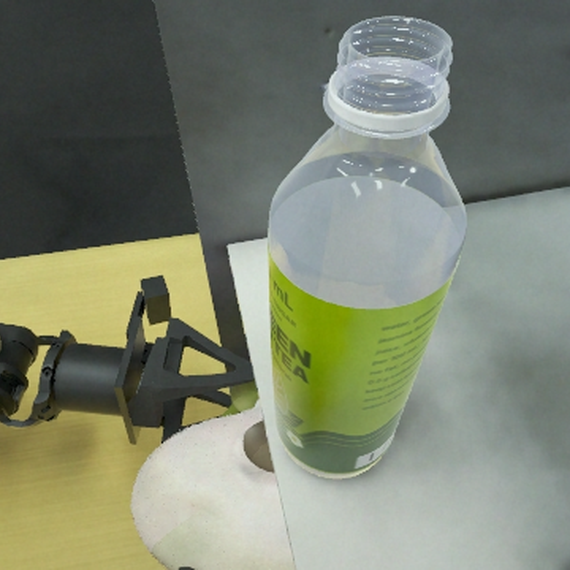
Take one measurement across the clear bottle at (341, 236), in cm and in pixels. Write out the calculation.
Actual size ~ 5.7 cm
Opposite edges: (270, 210), (452, 278)
Size in pixels = sqrt((452 - 270)**2 + (278 - 210)**2) = 194 px
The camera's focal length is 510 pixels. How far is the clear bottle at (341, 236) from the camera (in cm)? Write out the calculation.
Distance from the camera = focal length * actual size / size in pixels = 510 * 5.7 / 194 = 15.0 cm
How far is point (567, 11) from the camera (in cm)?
28.3
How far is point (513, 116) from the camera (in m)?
0.329
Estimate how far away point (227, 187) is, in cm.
32.5
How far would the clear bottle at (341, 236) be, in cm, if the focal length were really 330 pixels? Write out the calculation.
Distance from the camera = focal length * actual size / size in pixels = 330 * 5.7 / 194 = 9.7 cm
